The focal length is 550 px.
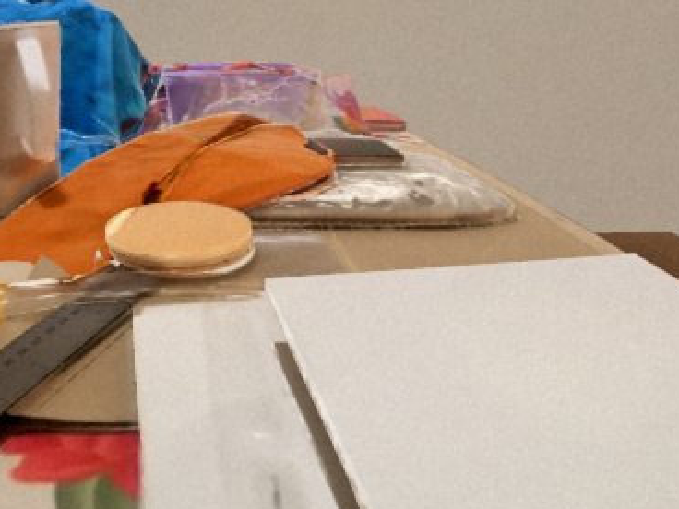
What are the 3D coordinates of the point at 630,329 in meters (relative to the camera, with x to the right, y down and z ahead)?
(0.120, 0.029, 0.205)

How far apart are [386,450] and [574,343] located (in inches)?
3.77

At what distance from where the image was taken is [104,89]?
0.587 metres

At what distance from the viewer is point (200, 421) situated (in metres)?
0.179

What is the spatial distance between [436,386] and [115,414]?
0.124 meters

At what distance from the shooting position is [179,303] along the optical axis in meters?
0.254

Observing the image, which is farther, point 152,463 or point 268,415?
point 268,415

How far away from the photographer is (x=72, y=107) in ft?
1.807

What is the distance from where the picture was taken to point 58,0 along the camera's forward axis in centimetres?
51.5

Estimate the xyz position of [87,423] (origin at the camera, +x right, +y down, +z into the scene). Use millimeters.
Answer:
(-96, 66, 192)

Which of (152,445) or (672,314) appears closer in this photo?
(152,445)

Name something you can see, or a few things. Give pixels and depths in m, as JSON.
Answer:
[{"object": "round tan disc", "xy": [185, 224], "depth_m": 0.331}, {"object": "orange cloth", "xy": [203, 165], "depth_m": 0.427}]

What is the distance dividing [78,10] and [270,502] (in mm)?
568

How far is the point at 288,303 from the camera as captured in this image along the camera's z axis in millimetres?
205

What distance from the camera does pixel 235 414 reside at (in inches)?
7.26

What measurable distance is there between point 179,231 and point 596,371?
239 millimetres

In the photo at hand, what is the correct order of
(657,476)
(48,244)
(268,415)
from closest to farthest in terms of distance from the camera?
(657,476), (268,415), (48,244)

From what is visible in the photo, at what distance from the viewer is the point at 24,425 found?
18.5 cm
